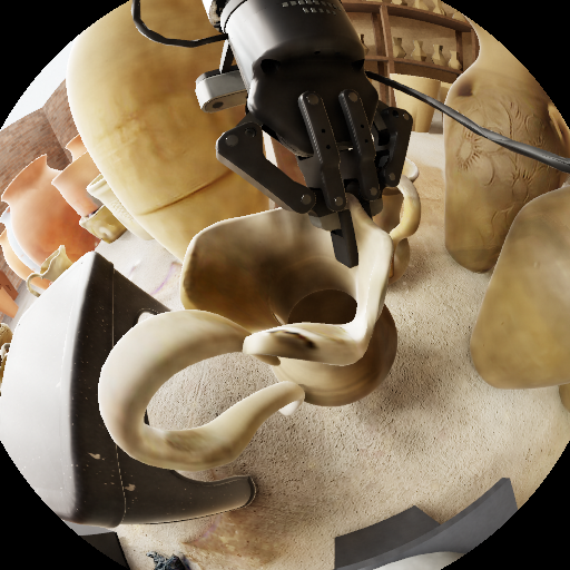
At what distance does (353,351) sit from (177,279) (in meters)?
0.597

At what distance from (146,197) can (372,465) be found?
1.913 feet

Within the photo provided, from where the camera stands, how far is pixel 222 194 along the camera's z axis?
376 mm

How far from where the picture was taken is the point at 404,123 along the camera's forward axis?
4.08 inches

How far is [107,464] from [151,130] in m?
0.397

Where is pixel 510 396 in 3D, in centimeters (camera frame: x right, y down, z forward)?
(42.7, 21.2, 22.7)

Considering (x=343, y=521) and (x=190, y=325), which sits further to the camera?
(x=343, y=521)

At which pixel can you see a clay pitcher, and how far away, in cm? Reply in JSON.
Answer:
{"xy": [287, 283], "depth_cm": 19.0}

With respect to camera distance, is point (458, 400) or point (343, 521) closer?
point (343, 521)

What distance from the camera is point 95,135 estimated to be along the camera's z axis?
0.688 feet

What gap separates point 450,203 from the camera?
1.187 ft

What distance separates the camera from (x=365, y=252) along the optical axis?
0.119 m

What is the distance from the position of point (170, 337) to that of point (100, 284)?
227 mm

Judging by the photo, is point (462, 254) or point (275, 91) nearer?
point (275, 91)

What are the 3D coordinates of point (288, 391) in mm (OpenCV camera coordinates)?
(3, 87, 169)

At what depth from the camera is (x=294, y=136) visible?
0.317 ft

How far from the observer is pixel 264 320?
0.131 metres

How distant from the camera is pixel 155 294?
56.3cm
